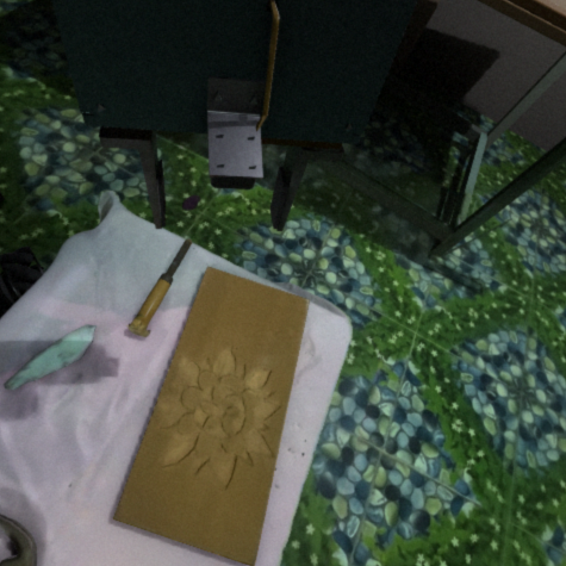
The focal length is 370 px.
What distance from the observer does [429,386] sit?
116.6 centimetres

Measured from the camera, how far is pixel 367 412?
106.8 centimetres

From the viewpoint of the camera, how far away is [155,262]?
58.7cm

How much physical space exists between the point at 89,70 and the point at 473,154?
5.704 feet

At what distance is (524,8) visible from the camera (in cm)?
70.7

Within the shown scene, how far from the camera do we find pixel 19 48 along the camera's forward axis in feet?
4.336

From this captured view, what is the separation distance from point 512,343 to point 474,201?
2.087ft

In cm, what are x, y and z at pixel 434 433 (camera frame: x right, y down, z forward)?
(44.1, 44.5, 109.9)

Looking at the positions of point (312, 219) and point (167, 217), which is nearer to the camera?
point (167, 217)

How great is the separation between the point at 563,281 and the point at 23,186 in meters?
1.987

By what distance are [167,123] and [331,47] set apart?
0.088m

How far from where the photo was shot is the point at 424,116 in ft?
6.038

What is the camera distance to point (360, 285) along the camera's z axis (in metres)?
1.270

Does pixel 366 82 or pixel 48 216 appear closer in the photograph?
pixel 366 82

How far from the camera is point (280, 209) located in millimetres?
272

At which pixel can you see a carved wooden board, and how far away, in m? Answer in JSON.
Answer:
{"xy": [194, 454], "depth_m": 0.460}

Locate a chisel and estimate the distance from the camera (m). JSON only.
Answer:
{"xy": [144, 315], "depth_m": 0.519}

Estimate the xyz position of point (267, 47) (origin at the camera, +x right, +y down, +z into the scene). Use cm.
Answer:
(-0.8, -10.7, 17.4)
